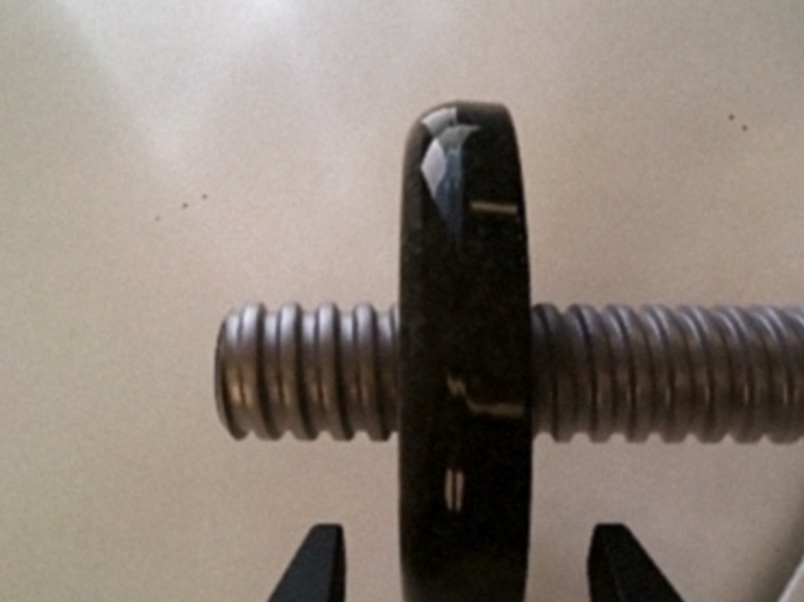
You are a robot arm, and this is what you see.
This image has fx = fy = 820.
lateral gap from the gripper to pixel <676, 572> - 5.1 centimeters to the right
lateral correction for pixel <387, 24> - left
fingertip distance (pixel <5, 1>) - 34.3 centimeters
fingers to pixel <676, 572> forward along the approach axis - 3.9 centimeters
